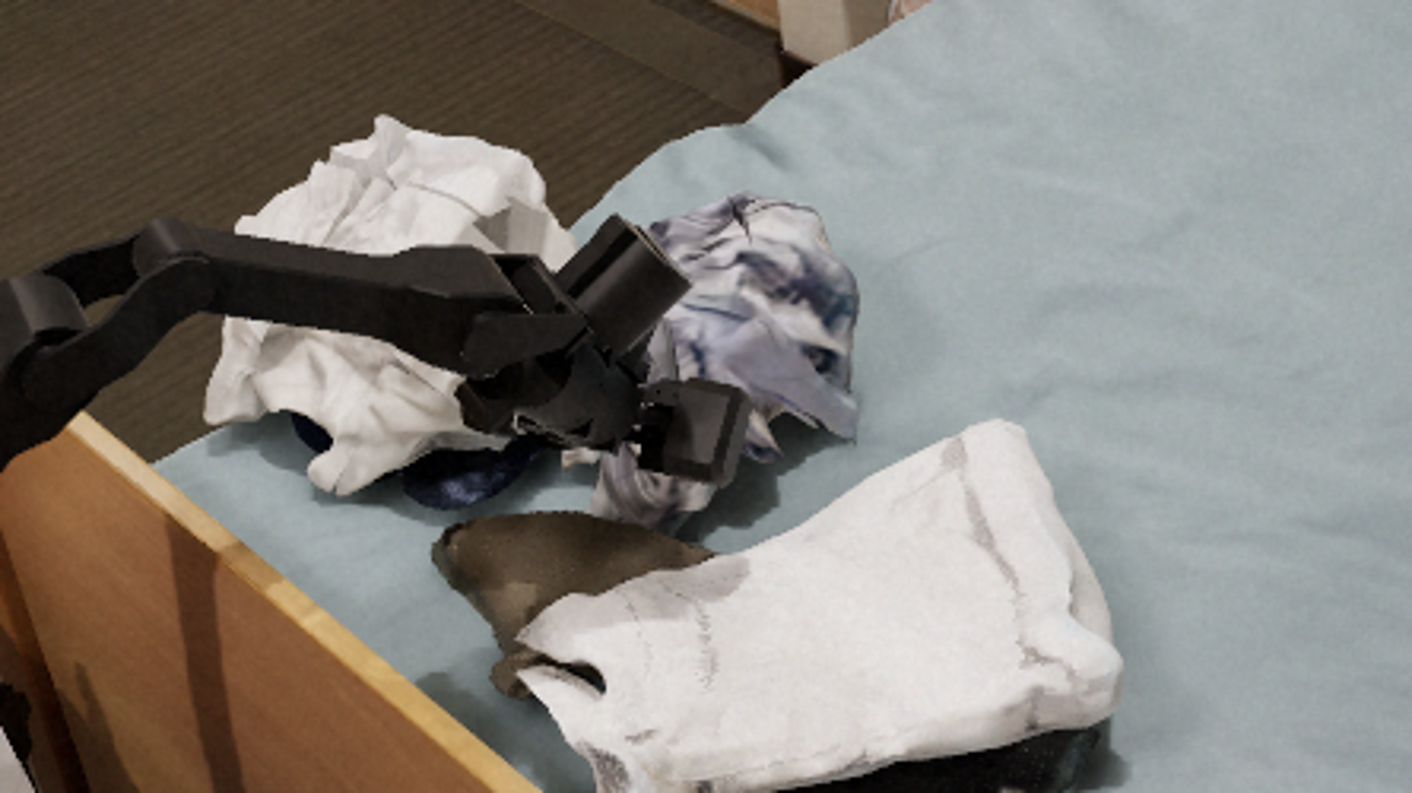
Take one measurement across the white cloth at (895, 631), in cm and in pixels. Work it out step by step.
Real size ≈ 33.2 cm
Opposite edges: (587, 760), (1084, 553)
Size in pixels = √((1084 − 587)² + (760 − 553)²) = 538 px
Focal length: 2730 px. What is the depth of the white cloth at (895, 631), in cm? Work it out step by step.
Depth = focal length × real size ÷ size in pixels = 2730 × 33.2 ÷ 538 = 168.5 cm
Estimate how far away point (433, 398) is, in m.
1.829
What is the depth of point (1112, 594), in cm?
172.1
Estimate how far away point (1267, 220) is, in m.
2.016
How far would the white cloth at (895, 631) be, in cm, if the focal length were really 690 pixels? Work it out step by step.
Depth = focal length × real size ÷ size in pixels = 690 × 33.2 ÷ 538 = 42.6 cm
